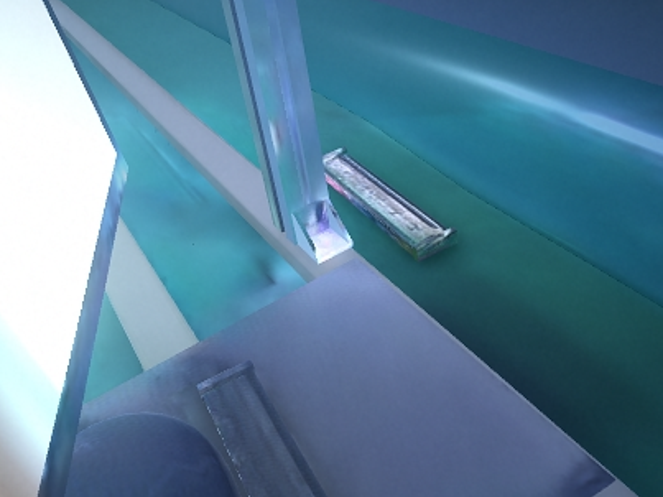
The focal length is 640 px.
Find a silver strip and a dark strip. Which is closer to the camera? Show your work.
Silver strip: at (402, 219), depth ≈ 55.8 cm
Dark strip: at (227, 402), depth ≈ 40.9 cm
Compare the depths: 40.9 < 55.8
Closer: dark strip
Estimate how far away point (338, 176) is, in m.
0.635
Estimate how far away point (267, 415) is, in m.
0.395
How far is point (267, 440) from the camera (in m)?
0.380
